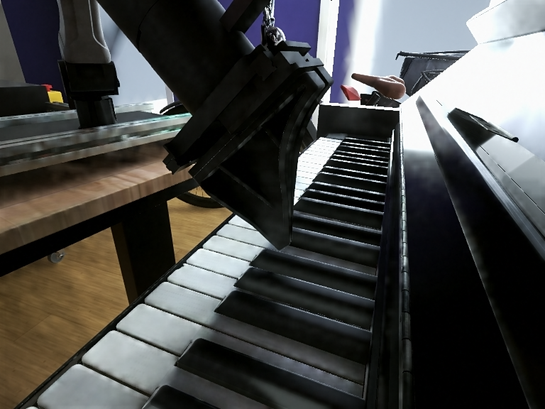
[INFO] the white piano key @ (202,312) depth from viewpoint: 20 cm
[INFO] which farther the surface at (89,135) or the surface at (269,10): The surface at (269,10)
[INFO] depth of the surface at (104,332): 20 cm
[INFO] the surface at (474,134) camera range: 13 cm
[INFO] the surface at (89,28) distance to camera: 45 cm
